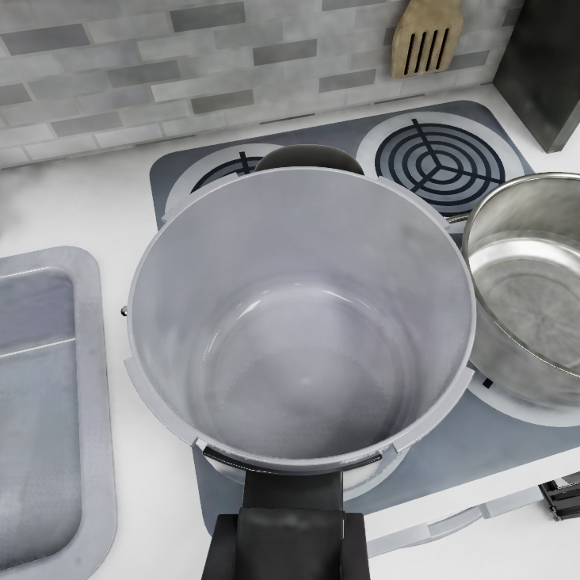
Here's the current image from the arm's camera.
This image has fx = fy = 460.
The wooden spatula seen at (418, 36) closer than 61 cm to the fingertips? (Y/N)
Y.
